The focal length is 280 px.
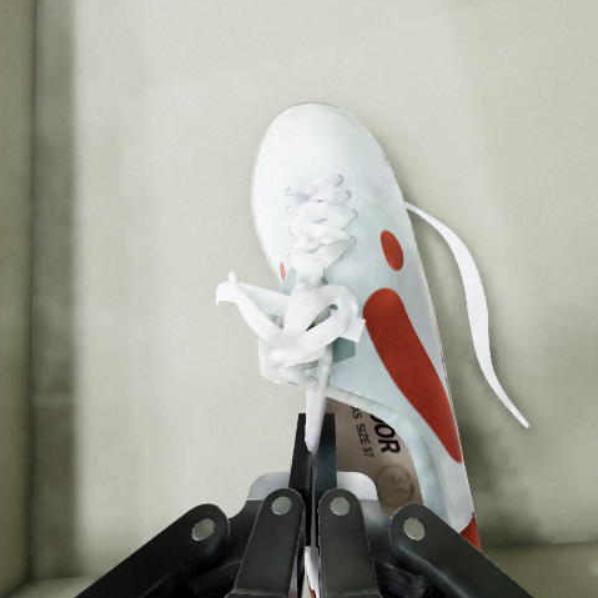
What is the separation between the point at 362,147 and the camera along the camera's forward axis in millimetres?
145

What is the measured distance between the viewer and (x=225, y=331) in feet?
0.626

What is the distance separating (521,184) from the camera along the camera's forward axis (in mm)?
155

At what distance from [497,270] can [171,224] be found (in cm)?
21.5

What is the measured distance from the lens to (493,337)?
15.2 centimetres

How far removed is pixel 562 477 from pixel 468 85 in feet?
0.775

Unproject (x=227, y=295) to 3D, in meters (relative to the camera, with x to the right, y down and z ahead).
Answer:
(-0.027, -0.002, 0.116)

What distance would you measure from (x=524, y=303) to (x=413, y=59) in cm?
17.6

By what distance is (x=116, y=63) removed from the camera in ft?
0.768

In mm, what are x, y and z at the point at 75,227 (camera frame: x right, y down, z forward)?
(-161, -54, 226)

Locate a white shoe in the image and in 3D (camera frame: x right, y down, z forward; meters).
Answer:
(340, 320), at (0.014, 0.006, 0.087)

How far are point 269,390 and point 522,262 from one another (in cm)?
16.9

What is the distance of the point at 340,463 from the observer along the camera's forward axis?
13.4 cm

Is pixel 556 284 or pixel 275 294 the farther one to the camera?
pixel 556 284

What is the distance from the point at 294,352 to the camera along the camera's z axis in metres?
0.089

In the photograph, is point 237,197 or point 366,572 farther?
point 237,197

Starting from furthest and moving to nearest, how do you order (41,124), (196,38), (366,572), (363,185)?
(41,124) > (196,38) > (363,185) > (366,572)

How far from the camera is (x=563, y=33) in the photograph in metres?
0.155
